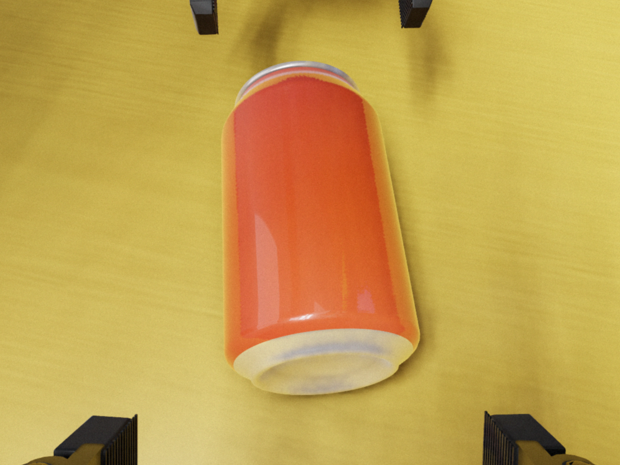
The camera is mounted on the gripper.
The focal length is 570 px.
What distance separates the spot at pixel (180, 142) from the red pop can at pixel (308, 301)? Tell me briefly.

About 0.139 m apart.

From this vantage point, how far off is the red pop can at pixel (308, 301)? Tell me briefly.

It's 0.165 m away.

Which is farther out, the spot at pixel (619, 396) or the spot at pixel (180, 142)? Tell me briefly.

I'd go with the spot at pixel (180, 142).

How long would a straight line from the spot at pixel (349, 311) to the spot at pixel (288, 143) be? Tell me briefly.

Roughly 0.064 m.

Let me check the distance from the spot at pixel (460, 123) to the spot at pixel (276, 159). Tell me briefly.

The distance is about 0.130 m.

What's the distance to the spot at pixel (349, 311) from the camera position? Tell me briefly.

I'd estimate 0.164 m.

checking depth order, the spot at pixel (460, 123) or the spot at pixel (276, 159) nearer the camera? Tell me briefly.

Closer: the spot at pixel (276, 159)

Tell me the distance from the viewpoint to the spot at pixel (288, 143). Tell me briefly.

It's roughly 0.194 m from the lens.

